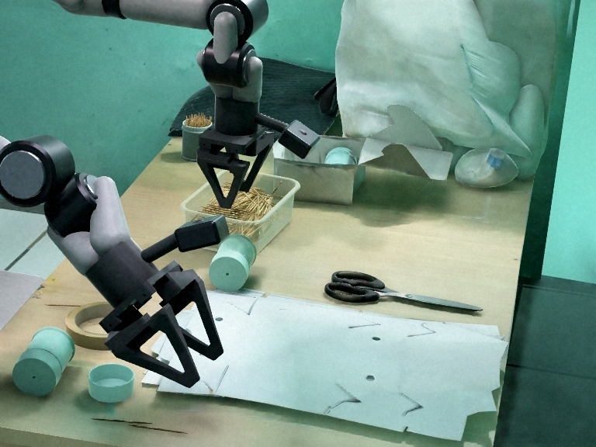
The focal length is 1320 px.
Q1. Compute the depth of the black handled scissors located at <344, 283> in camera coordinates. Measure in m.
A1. 1.65 metres

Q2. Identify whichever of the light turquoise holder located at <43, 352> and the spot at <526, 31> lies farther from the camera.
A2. the spot at <526, 31>

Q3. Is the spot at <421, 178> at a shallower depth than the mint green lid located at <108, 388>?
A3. no

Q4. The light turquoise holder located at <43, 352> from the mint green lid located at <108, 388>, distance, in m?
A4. 0.08 metres

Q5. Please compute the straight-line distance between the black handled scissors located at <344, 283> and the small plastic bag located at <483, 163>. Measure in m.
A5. 0.42 metres

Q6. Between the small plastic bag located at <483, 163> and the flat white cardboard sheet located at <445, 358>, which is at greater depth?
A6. the small plastic bag

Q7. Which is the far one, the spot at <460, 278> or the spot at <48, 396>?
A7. the spot at <460, 278>

